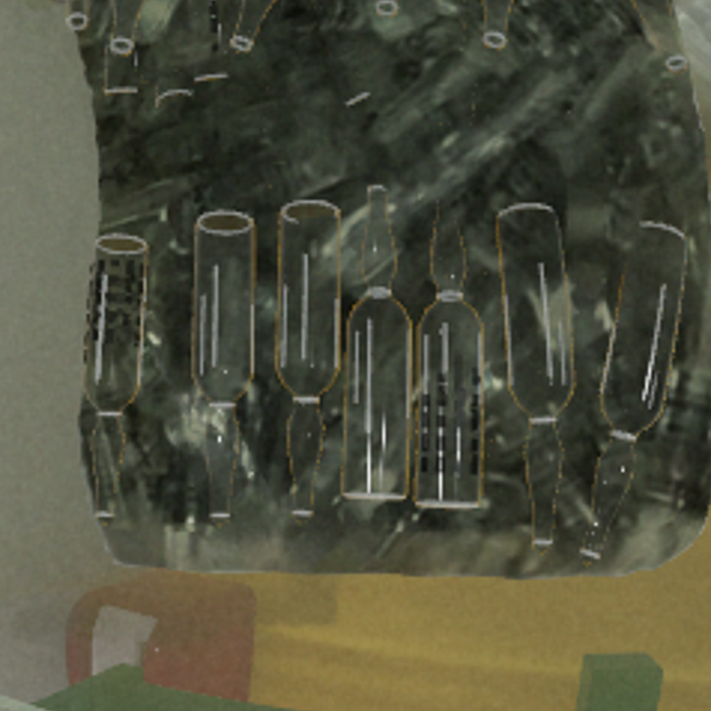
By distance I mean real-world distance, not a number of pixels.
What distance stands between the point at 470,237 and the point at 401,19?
6.1 centimetres

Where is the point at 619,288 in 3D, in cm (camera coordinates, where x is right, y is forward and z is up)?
(6.8, 14.8, 1.8)

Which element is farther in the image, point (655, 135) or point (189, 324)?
point (189, 324)

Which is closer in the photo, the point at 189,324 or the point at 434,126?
the point at 434,126

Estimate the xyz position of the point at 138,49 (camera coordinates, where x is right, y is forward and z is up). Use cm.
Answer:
(-6.4, 17.2, 10.0)

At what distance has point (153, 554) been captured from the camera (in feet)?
0.517

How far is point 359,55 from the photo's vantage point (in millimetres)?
154

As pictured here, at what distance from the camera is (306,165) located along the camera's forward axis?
0.169 m

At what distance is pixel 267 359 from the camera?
0.562ft

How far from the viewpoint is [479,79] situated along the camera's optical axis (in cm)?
14.5

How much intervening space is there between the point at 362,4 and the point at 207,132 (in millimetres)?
61

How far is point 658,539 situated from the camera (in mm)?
146

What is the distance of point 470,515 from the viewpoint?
0.159m

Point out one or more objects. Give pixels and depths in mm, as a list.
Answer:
- ampoule (437,419): 143 mm

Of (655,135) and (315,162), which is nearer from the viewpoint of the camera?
(655,135)

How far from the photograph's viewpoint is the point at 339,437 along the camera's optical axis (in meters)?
0.166

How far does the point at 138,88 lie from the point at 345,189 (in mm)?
77
